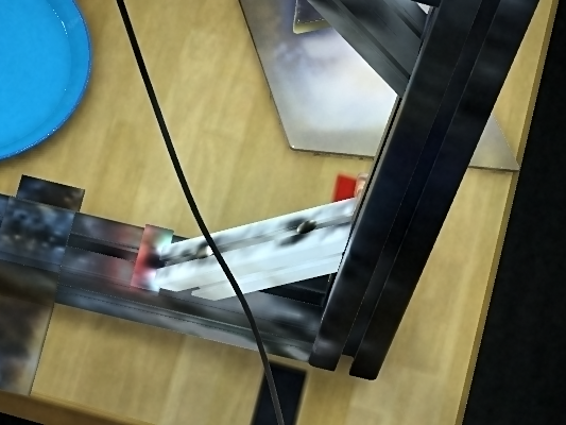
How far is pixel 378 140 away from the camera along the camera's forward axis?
174.2 cm

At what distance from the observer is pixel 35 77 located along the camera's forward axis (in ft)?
5.67

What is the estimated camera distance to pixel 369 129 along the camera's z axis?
174.6cm

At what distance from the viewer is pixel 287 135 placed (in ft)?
5.69

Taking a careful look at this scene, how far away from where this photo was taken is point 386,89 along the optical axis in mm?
1764

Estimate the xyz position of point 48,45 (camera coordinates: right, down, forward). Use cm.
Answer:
(-15.4, -11.0, 174.4)

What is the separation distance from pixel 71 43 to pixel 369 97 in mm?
200

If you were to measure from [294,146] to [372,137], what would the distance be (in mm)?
53

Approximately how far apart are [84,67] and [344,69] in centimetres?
17.5

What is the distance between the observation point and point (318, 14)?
1.77m

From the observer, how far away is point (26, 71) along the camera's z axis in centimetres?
173.0

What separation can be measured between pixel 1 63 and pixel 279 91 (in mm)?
184

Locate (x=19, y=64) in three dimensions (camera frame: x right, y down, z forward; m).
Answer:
(-0.172, -0.097, 1.732)

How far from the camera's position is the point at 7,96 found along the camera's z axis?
1718 millimetres

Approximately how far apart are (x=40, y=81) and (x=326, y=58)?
0.19m

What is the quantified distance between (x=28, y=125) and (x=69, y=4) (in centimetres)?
9.7

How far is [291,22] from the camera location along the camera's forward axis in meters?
1.78

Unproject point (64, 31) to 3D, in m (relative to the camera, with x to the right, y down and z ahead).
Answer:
(-0.145, -0.120, 1.751)
